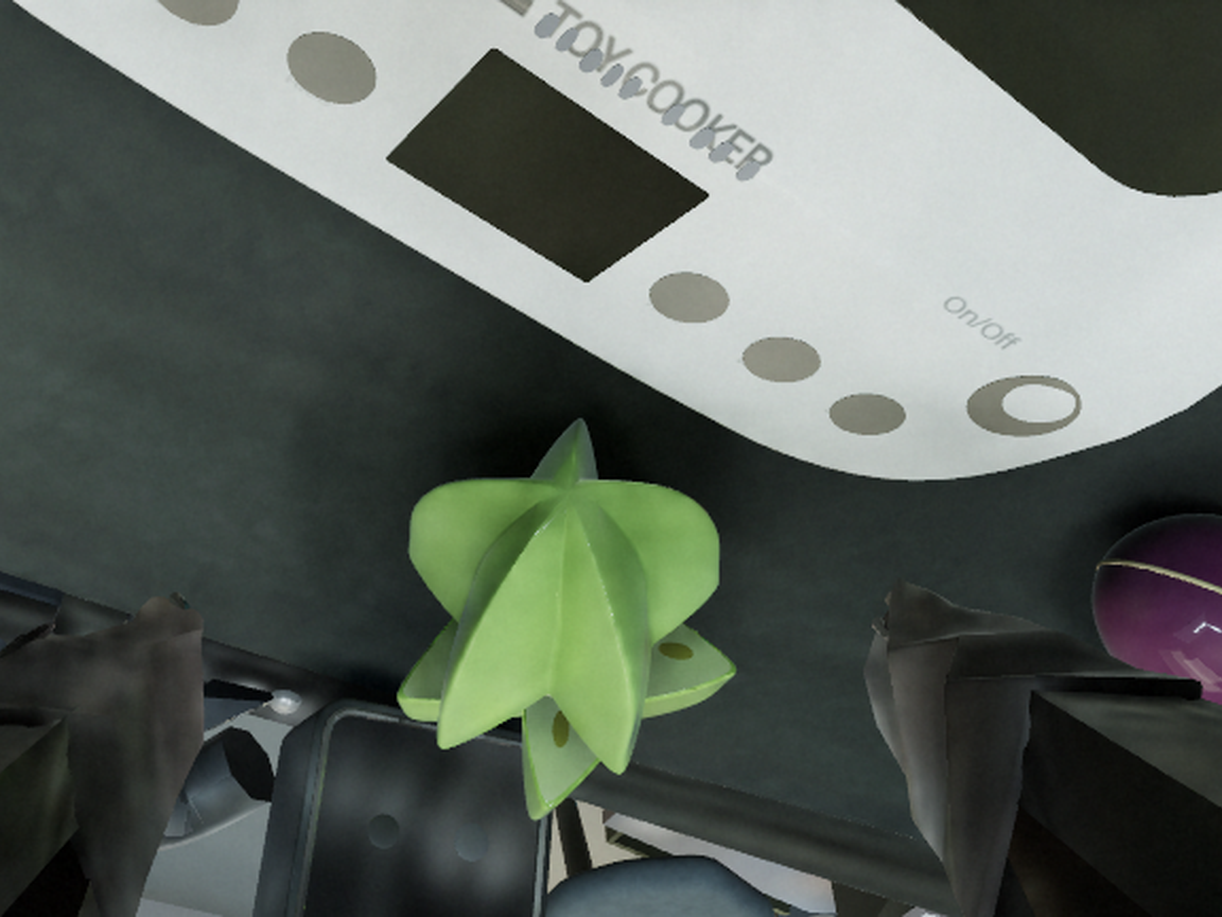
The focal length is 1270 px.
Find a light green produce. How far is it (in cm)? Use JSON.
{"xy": [516, 593], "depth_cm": 15.8}
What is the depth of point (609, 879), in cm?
68.1
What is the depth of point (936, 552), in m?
0.216
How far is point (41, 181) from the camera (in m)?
0.167
